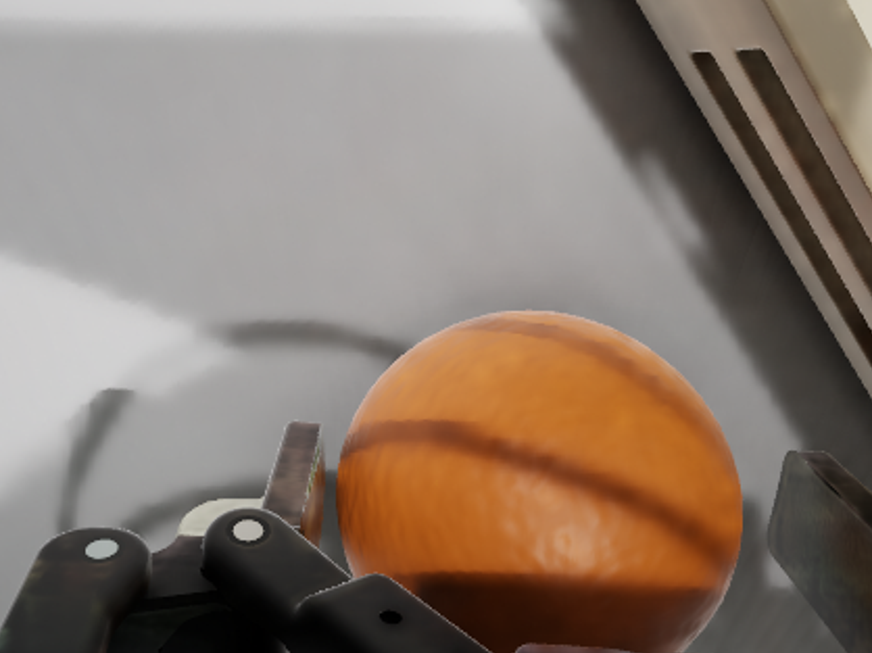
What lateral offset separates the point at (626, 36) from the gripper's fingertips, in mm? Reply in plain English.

The left/right gap between the gripper fingers and the point at (626, 36) measures 15 mm right.

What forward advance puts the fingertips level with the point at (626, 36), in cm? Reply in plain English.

The approach depth from the fingertips to the point at (626, 36) is about 1.9 cm.

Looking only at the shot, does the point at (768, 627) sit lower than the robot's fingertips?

Yes.

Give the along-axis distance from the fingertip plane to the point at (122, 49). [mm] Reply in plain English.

Only counting the approach direction, the point at (122, 49) is forward of the fingertip plane by 18 mm.

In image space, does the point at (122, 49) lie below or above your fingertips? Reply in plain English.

The point at (122, 49) appears above the fingertips in the camera image.

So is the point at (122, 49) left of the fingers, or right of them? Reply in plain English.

With the gripper as reference, the point at (122, 49) sits to the left.

